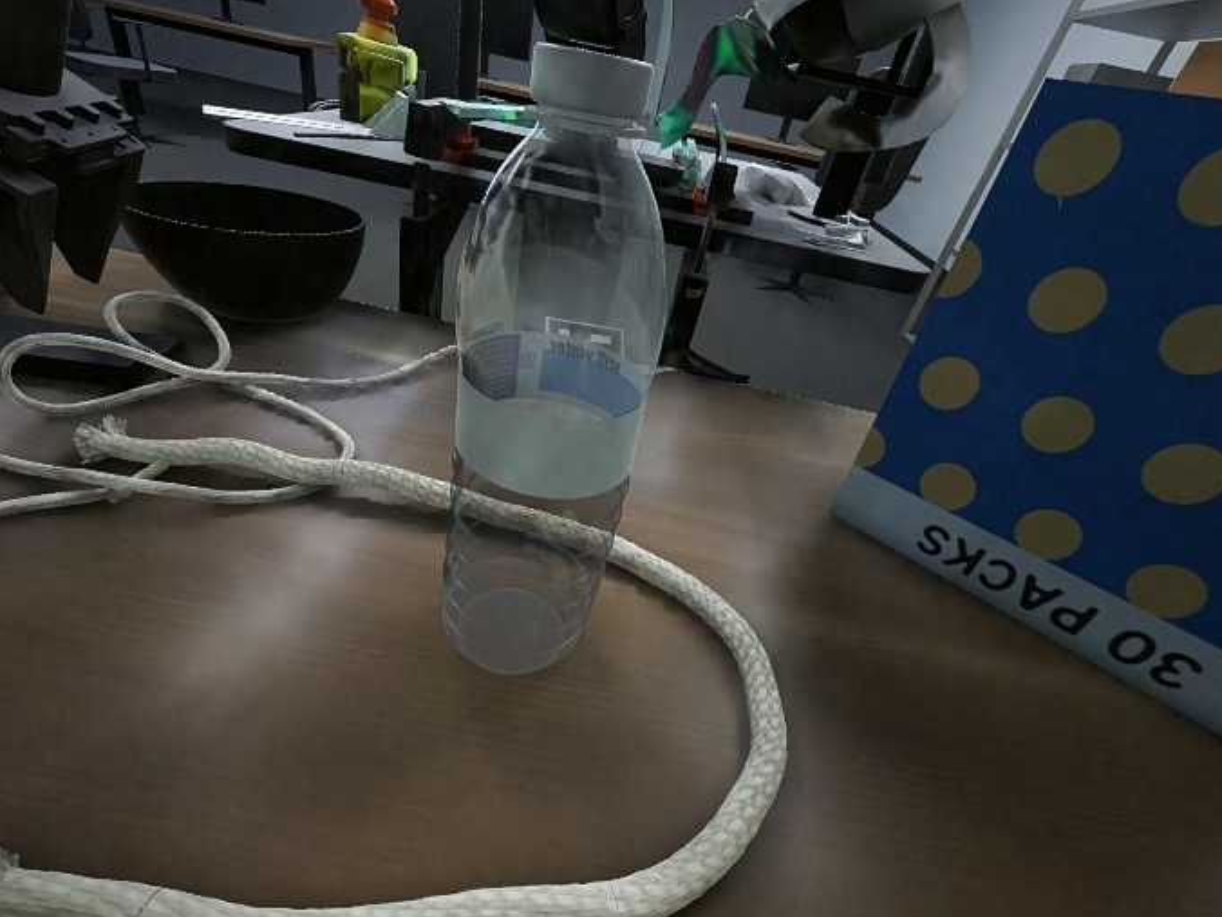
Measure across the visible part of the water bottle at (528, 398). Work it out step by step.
Actual span: about 5.4 cm
Endpoints: (457, 391), (643, 410)
Apparent span = sqrt((643 - 457)^2 + (410 - 391)^2) = 187 px
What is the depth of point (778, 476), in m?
0.401
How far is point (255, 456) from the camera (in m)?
0.295
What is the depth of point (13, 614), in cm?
22.0
